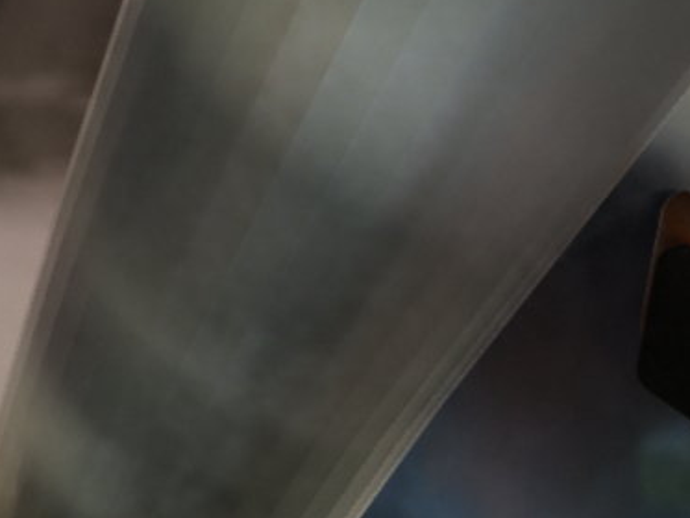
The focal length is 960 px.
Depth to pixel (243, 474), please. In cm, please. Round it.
about 11 centimetres
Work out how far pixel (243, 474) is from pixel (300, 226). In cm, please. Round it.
about 4 centimetres
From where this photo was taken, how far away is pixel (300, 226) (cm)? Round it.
about 9 centimetres
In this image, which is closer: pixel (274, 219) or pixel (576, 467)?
pixel (274, 219)
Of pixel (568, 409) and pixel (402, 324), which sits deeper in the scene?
pixel (568, 409)
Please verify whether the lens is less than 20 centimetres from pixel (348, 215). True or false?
true
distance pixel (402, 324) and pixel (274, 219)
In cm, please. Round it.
about 2 centimetres
